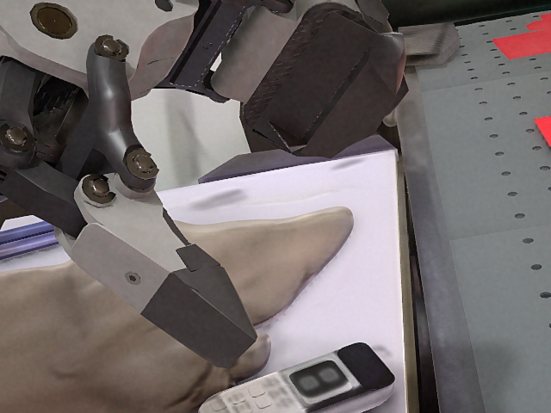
### Am I right that point (x=7, y=373) is closer to the camera than point (x=35, y=15), or not?
no

### Am I right that point (x=240, y=193) is closer to the camera than point (x=210, y=93), or not?
no

### Am I right that point (x=184, y=289) is closer to the camera than point (x=462, y=72), or not?
yes

### What's the z-distance of point (x=157, y=220) from the camera? Round it.
around 0.30 m

### Tell me the distance between point (x=184, y=289) and point (x=462, y=72). Round it.
around 0.70 m

### Distance of point (x=7, y=373) relative to point (x=210, y=93)? Round it.
around 0.33 m

